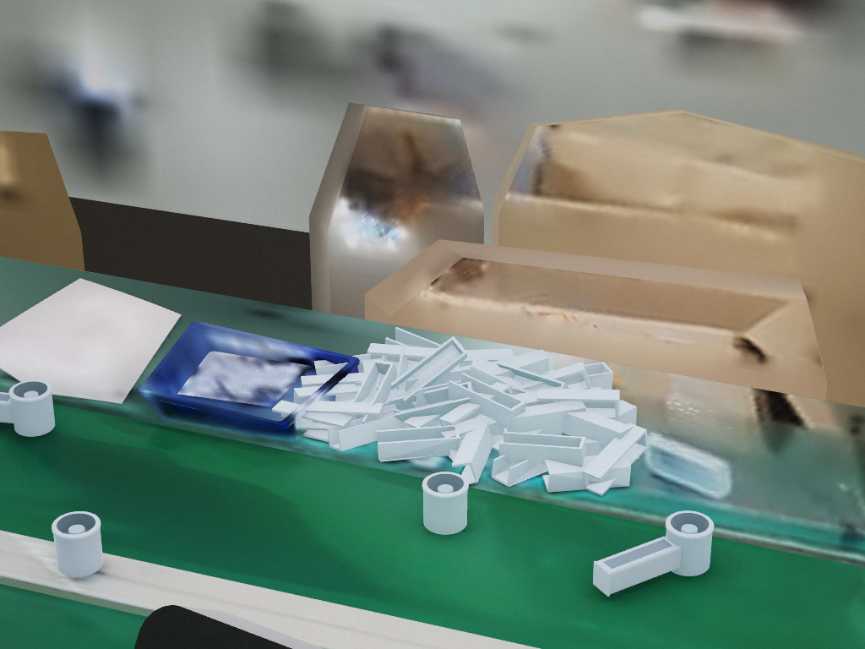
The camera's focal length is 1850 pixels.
Can you tell whether the plastic cup located at x=72, y=527 is broader than 0.07 m?
Answer:
nope
Which has the larger depth value, the plastic cup located at x=72, y=527 or the flat white slab?
Answer:
flat white slab
Camera distance of the dark blue tray located at x=189, y=406 in m? No need to be exact. Number only.
Answer:
2.4
